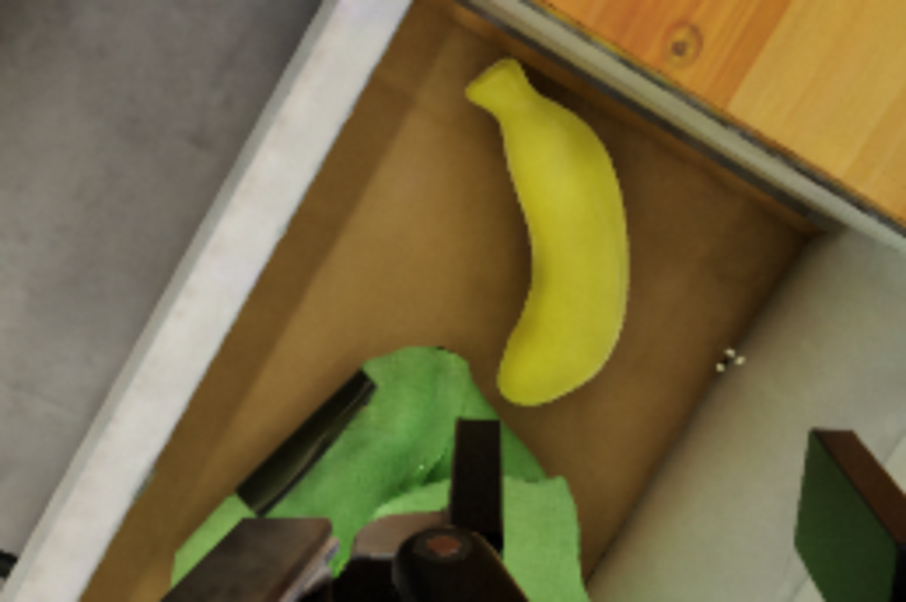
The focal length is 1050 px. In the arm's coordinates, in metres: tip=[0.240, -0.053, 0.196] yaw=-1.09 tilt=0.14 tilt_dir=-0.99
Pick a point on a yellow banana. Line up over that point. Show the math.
Yellow banana: at (554, 173)
Spot straight below the gripper: (512, 261)
Error right in the picture ≈ 0.004 m
Error up in the picture ≈ 0.031 m
Picture right, in the arm's axes = (cos(yaw), sin(yaw)) = (cos(-1.09), sin(-1.09)) = (0.462, -0.887)
Picture up, in the arm's axes = (-sin(yaw), cos(yaw)) = (0.887, 0.462)
Move = error right × picture right + error up × picture up = 0.004 × (0.462, -0.887) + 0.031 × (0.887, 0.462) = (0.029, 0.011) m
Goal = tip + move = (0.240, -0.053) + (0.029, 0.011) = (0.269, -0.042) m
Length of the move = √(0.029² + 0.011²) = 0.031 m
Lined up already (within 0.02 m)? 0.031 ≥ 0.02, so no
